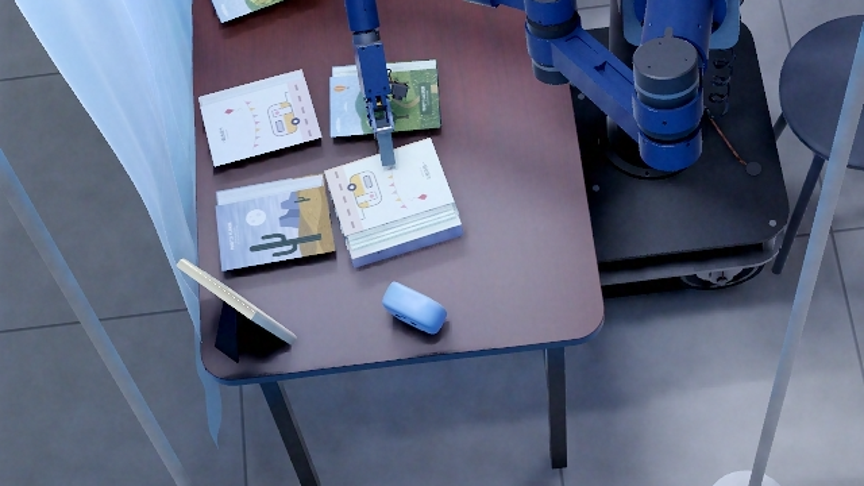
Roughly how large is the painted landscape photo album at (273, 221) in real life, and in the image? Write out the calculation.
Actual span ≈ 17.8 cm
Opposite edges: (217, 231), (329, 212)
Span in pixels = √((329 - 217)² + (231 - 212)²) = 114 px
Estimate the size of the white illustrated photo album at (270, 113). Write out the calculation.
Actual span ≈ 17.6 cm
Opposite edges: (206, 131), (311, 103)
Span in pixels = √((311 - 206)² + (131 - 103)²) = 109 px
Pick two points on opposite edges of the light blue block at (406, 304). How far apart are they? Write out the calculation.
Actual span ≈ 9.8 cm
Opposite edges: (384, 293), (442, 322)
Span in pixels = √((442 - 384)² + (322 - 293)²) = 65 px
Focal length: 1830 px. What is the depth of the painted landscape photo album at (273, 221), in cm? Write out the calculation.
Distance from the camera = focal length × actual span / span in pixels = 1830 × 17.8 / 114 = 285.7 cm
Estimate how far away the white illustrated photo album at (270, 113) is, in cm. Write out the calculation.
Distance from the camera = focal length × actual span / span in pixels = 1830 × 17.6 / 109 = 295.5 cm
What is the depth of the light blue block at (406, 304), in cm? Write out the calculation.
Distance from the camera = focal length × actual span / span in pixels = 1830 × 9.8 / 65 = 275.9 cm
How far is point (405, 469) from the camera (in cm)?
349.3
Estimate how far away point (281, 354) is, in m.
2.808
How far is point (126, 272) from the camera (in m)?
3.726
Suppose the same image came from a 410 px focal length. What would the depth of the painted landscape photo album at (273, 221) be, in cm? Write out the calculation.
Distance from the camera = focal length × actual span / span in pixels = 410 × 17.8 / 114 = 64.0 cm
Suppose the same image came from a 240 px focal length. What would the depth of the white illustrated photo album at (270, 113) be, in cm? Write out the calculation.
Distance from the camera = focal length × actual span / span in pixels = 240 × 17.6 / 109 = 38.8 cm
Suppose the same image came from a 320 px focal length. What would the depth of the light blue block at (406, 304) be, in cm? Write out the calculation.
Distance from the camera = focal length × actual span / span in pixels = 320 × 9.8 / 65 = 48.2 cm
